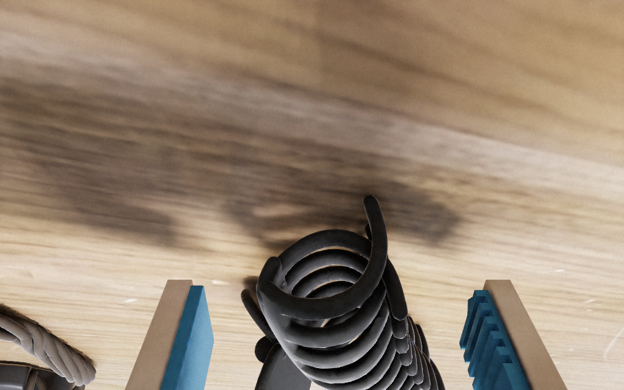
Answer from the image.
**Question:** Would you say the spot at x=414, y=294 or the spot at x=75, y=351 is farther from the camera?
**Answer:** The spot at x=75, y=351

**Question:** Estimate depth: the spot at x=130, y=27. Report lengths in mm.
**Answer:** 73 mm

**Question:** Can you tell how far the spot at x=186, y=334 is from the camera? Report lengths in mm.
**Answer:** 98 mm

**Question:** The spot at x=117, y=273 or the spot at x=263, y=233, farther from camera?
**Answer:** The spot at x=117, y=273

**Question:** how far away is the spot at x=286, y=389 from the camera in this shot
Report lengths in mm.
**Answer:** 142 mm

